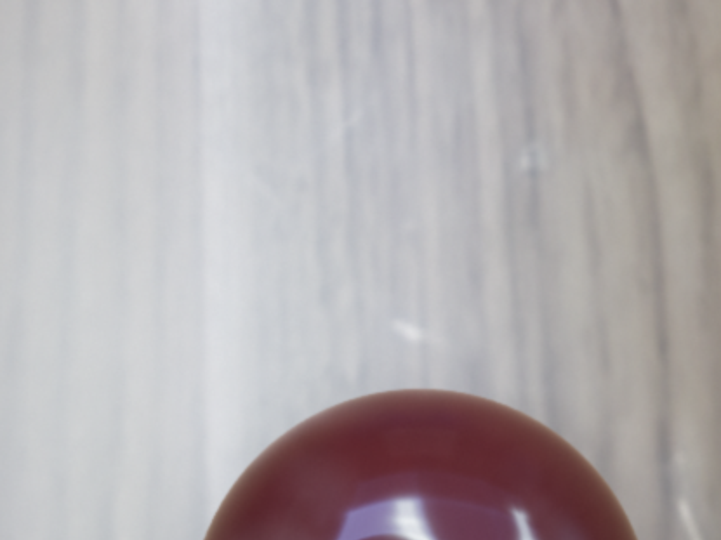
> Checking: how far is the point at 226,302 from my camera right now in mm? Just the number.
381
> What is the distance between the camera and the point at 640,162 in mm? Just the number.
386
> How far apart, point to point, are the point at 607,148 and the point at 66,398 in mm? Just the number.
82
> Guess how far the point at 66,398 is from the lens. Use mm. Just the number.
376
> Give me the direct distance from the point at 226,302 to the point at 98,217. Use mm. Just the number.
22
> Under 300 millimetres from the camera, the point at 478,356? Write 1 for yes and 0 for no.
0
